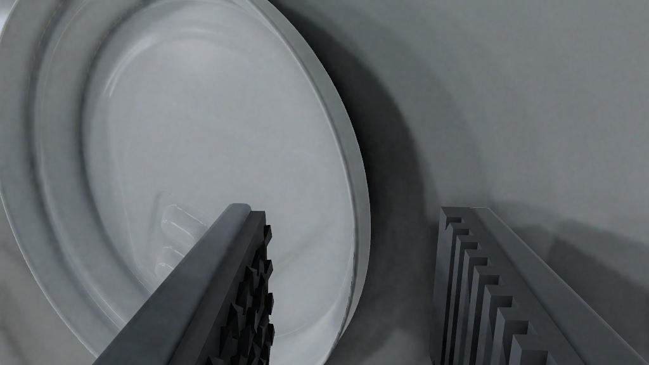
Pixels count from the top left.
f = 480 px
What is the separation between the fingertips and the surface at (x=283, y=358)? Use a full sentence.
The surface at (x=283, y=358) sits 37 mm from the gripper's fingertips.

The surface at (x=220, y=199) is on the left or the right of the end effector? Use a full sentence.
To bring the tool in line with the surface at (x=220, y=199), nudge it left.

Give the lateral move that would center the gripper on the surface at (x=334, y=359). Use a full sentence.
Relative to the jaws, the side-to-side position of the surface at (x=334, y=359) is 3 mm to the left.

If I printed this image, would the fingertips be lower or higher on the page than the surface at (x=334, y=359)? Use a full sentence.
In the image, the fingertips appear higher than the surface at (x=334, y=359).

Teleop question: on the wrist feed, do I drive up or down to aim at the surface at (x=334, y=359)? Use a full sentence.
Aiming the end effector at the surface at (x=334, y=359) requires, in the camera image, a move down.

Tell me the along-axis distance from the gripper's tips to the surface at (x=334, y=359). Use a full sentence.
In the gripper's forward direction, the gap from the tips to the surface at (x=334, y=359) measures 25 mm.

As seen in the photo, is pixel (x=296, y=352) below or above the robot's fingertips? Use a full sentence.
Pixel (x=296, y=352) appears below the robot's fingertips in the photo.

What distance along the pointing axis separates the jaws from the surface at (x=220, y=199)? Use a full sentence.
Depth-wise, along the approach, the surface at (x=220, y=199) lies in front of the fingers by 35 mm.

